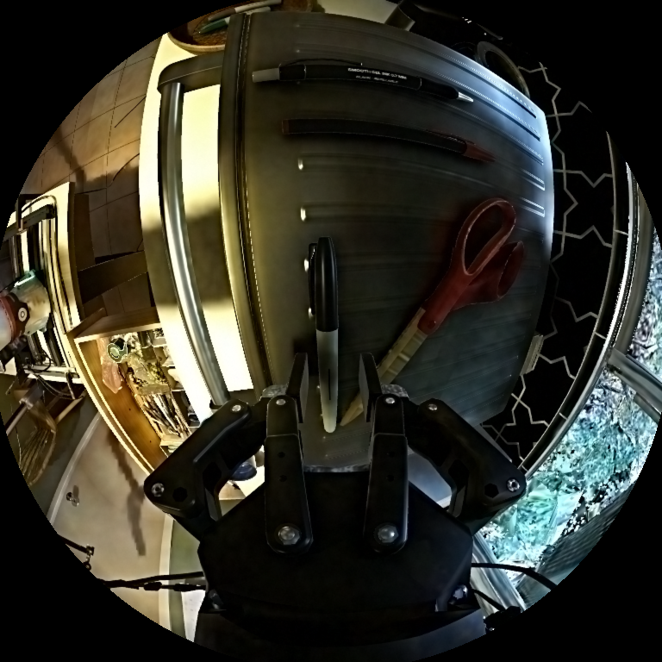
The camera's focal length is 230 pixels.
Which one is more in the foreground, the slim marker at (323,346) or the spot at (137,240)?
Answer:
slim marker at (323,346)
What distance separates the red handled scissors at (427,316) from the camera in millimeters? Leave out the unit.
Answer:
142
From the camera, how far is the wooden chair at (75,402) in millimeters? Leave out the unit.
Answer:
824
How much distance separates the camera from the spot at (103,461) in millimeters? Leave out the unit.
Answer:
744
